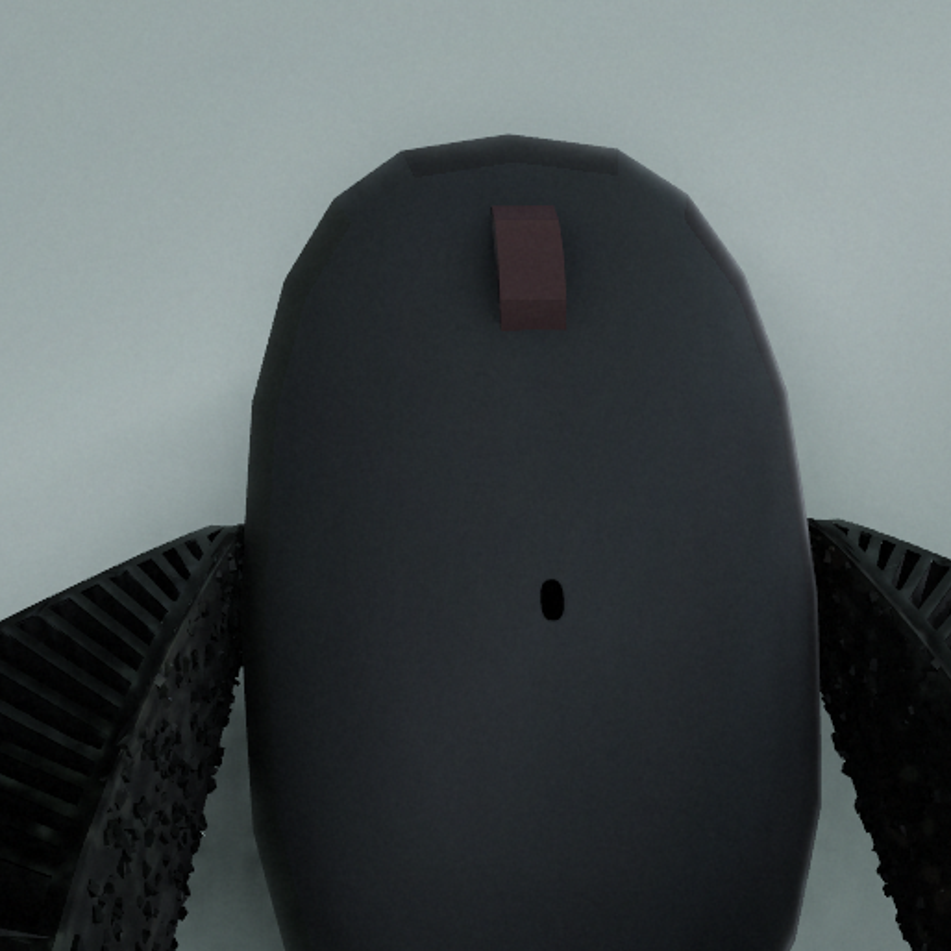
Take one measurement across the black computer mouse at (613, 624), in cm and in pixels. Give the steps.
Physical size ≈ 5.6 cm
Edges: (242, 641), (817, 616)
Size in the image = √((817 − 242)² + (641 − 616)²) = 576 px
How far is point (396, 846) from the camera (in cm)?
10.0
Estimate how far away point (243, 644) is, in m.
0.118
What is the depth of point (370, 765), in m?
0.102
